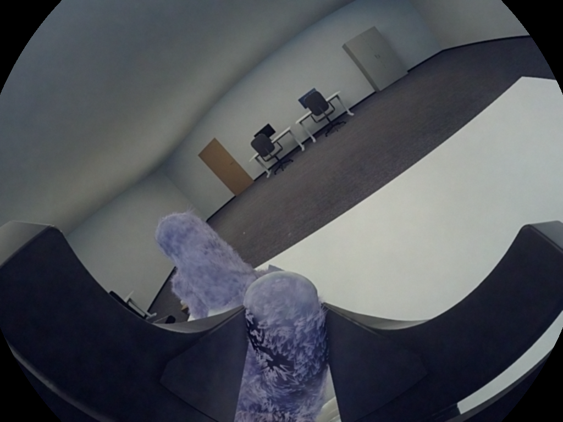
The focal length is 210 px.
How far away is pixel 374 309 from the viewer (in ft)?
0.819

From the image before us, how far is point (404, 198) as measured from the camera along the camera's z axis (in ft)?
1.214

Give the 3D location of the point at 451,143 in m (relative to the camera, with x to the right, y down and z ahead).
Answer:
(0.397, -0.157, 0.359)

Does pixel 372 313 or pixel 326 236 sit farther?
pixel 326 236

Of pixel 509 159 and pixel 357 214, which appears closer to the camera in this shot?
pixel 509 159

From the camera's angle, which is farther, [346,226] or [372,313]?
[346,226]

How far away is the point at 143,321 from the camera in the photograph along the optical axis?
2.4 centimetres

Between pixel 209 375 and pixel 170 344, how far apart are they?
0.024 metres

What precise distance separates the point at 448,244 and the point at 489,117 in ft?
1.285

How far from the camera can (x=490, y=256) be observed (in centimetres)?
16.4

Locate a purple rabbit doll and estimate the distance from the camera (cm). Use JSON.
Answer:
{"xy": [275, 391], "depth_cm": 8.3}

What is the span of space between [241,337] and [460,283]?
0.257 meters

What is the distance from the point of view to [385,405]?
0.033 m

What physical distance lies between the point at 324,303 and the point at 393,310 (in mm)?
189

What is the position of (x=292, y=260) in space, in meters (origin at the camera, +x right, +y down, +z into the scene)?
(0.026, 0.118, 0.493)

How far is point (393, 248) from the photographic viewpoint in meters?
0.305

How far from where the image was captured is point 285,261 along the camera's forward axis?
1.670ft

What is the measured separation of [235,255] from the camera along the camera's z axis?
0.588 feet
